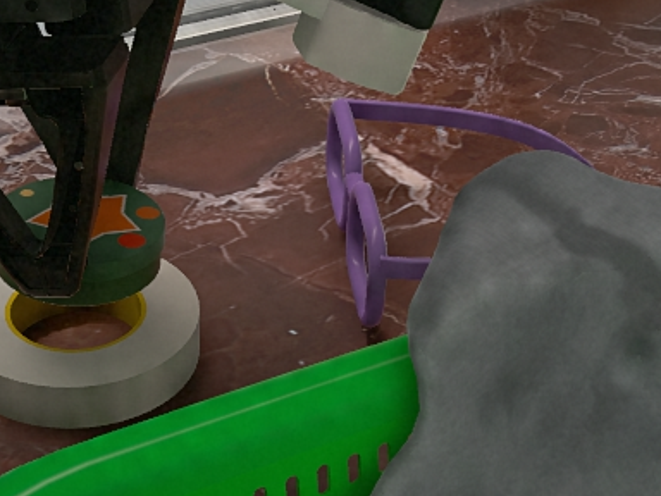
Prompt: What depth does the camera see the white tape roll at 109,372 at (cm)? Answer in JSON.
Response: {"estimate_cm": 47.5}

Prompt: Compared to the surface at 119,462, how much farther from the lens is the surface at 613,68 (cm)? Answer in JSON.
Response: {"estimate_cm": 35.4}

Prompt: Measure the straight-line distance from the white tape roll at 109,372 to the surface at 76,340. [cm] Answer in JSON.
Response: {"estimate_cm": 3.9}

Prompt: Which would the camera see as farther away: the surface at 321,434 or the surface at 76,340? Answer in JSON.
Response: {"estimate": "surface at 76,340"}

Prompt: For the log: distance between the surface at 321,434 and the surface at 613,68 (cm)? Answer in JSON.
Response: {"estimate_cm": 37.3}

